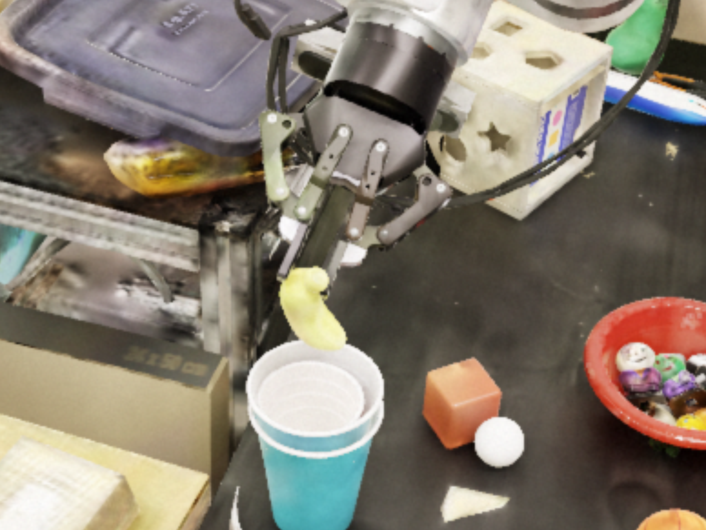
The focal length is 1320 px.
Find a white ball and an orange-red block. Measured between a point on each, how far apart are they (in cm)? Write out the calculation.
White ball: at (494, 434), depth ≈ 104.6 cm
Orange-red block: at (470, 396), depth ≈ 105.5 cm
Difference in the image plane ≈ 3.5 cm
Depth difference = 105.5 - 104.6 = 0.9 cm
Total distance = √(difference in the image plane² + depth difference²) = √(3.5² + 0.9²) = 3.6 cm
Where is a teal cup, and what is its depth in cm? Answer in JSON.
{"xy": [317, 498], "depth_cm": 95.0}
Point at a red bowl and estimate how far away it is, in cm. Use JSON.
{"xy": [674, 328], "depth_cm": 116.6}
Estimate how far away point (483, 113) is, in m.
1.275
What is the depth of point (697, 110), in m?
1.459
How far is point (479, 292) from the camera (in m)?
1.231
